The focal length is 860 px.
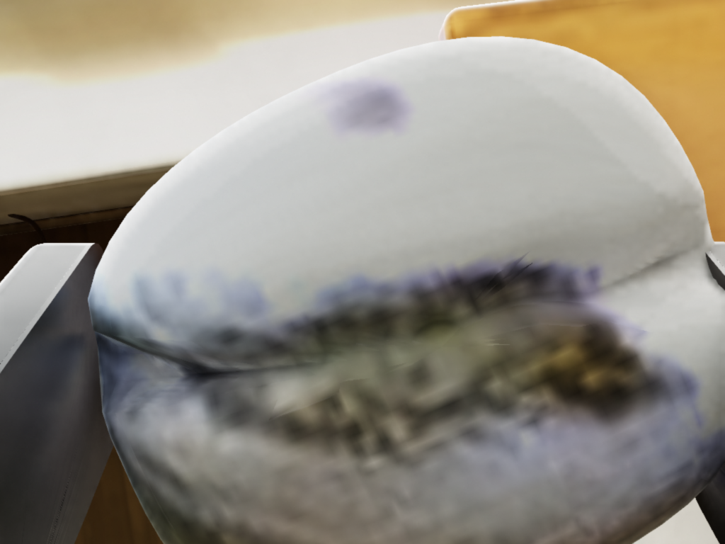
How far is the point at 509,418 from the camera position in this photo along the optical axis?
6.7 centimetres

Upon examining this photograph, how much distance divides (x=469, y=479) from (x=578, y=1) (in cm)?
9.9

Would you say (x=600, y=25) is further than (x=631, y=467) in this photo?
Yes

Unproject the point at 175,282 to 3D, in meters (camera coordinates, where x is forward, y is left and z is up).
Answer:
(0.070, 0.015, -0.001)

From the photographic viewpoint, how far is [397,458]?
0.219 feet

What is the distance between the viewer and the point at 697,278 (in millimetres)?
78

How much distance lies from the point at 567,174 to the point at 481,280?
0.011m

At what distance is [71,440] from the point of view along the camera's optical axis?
0.077 m

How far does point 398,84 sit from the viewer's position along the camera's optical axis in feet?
0.235

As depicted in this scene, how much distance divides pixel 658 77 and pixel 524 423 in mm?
93

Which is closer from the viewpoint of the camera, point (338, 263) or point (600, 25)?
point (338, 263)

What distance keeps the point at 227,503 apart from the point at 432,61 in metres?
0.040

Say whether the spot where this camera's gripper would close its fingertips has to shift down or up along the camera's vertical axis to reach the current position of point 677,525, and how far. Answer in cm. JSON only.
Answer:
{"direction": "down", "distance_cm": 8.3}

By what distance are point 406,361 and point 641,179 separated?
25 millimetres

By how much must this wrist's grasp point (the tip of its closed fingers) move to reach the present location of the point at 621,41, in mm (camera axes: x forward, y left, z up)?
(46, -39, 42)

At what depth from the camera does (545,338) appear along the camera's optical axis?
0.068 meters

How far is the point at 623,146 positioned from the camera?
72 millimetres

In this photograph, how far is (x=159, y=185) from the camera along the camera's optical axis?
0.076 m

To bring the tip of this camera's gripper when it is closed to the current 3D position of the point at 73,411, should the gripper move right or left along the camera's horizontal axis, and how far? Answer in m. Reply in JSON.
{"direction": "left", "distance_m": 0.029}

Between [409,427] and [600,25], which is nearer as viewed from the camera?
[409,427]

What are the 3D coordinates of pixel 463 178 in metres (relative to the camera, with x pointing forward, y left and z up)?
(0.068, -0.008, 0.007)

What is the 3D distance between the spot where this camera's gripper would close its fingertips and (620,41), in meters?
0.074

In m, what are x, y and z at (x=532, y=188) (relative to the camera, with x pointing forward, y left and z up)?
(0.069, -0.013, 0.007)

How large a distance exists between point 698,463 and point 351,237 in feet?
0.115

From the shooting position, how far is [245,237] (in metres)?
0.069
